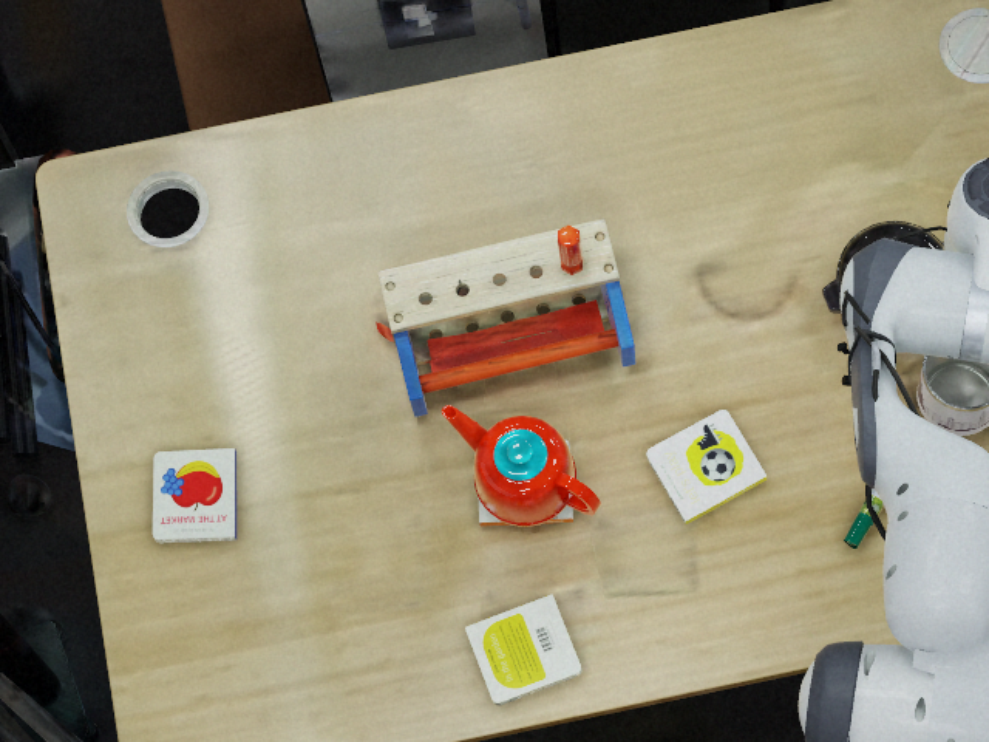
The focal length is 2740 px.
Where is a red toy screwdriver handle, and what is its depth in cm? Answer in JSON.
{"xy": [569, 257], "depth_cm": 285.3}
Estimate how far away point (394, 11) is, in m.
3.313
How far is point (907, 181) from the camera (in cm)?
303.7
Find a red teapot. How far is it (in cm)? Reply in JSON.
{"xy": [560, 493], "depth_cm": 287.4}
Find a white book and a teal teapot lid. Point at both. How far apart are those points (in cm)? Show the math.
White book: pixel (700, 479), depth ≈ 292.3 cm
Teal teapot lid: pixel (521, 445), depth ≈ 284.6 cm
Gap across the image ≈ 19.6 cm
Depth gap = 292.3 - 284.6 = 7.7 cm
Straight-line distance = sqrt(gap across the image^2 + depth gap^2) = sqrt(19.6^2 + 7.7^2) = 21.1 cm
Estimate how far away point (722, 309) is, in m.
3.002
